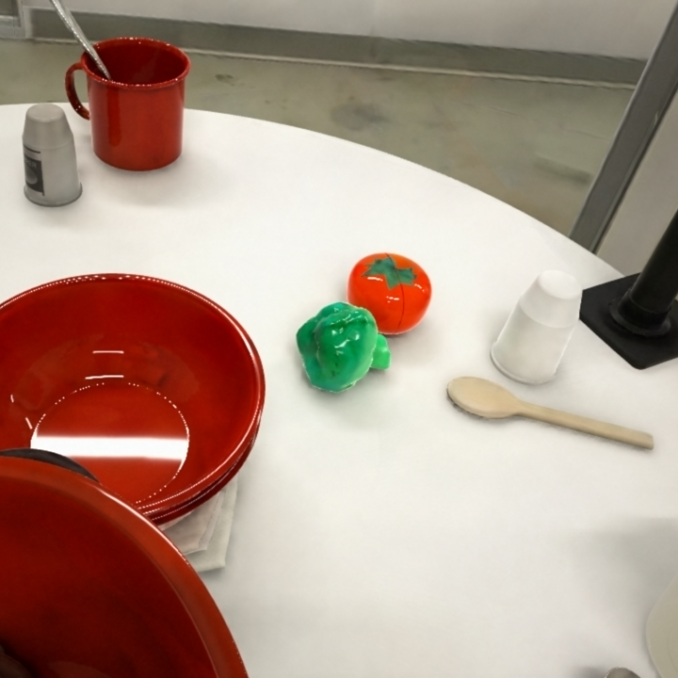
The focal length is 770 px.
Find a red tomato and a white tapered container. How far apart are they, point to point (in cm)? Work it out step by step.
Red tomato: pixel (409, 298), depth: about 50.7 cm
White tapered container: pixel (521, 352), depth: about 50.2 cm
Gap across the image: about 8.0 cm
Depth gap = 50.7 - 50.2 = 0.5 cm
Straight-line distance = sqrt(gap across the image^2 + depth gap^2) = sqrt(8.0^2 + 0.5^2) = 8.0 cm
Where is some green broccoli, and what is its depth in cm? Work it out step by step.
Location: (336, 339)
Edges: (303, 364), (376, 327)
Apparent span = sqrt((376 - 303)^2 + (364 - 327)^2) = 82 px
Real span: about 5.1 cm
Distance from the camera = focal length * real span / apparent span = 770 * 5.1 / 82 = 47.9 cm
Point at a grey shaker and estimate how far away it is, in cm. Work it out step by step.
Location: (51, 127)
Edges: (50, 103), (53, 207)
Apparent span = sqrt((53 - 50)^2 + (207 - 103)^2) = 104 px
Real span: about 7.8 cm
Distance from the camera = focal length * real span / apparent span = 770 * 7.8 / 104 = 57.8 cm
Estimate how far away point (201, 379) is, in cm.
44.3
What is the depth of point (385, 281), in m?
0.511
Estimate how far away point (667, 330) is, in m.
0.555
